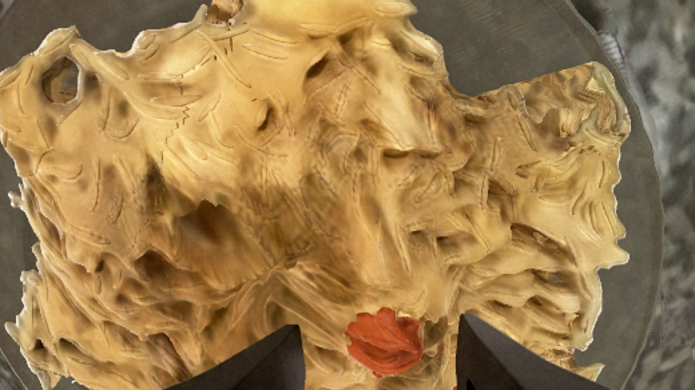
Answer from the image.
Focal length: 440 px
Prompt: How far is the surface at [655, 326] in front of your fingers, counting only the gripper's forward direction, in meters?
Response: Around 0.043 m to go.

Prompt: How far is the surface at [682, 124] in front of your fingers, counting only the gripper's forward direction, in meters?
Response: Around 0.043 m to go.

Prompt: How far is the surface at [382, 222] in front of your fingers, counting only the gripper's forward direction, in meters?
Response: Around 0.014 m to go.

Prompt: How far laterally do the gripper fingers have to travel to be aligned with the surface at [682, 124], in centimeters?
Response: My estimate is 9.4 cm right.

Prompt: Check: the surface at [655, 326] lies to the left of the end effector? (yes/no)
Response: no

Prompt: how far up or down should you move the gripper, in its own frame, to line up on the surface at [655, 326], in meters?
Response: The gripper should go 0.032 m down.

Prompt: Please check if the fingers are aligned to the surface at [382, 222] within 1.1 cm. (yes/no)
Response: no

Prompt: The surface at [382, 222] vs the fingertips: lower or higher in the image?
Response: The surface at [382, 222] is higher in the image.

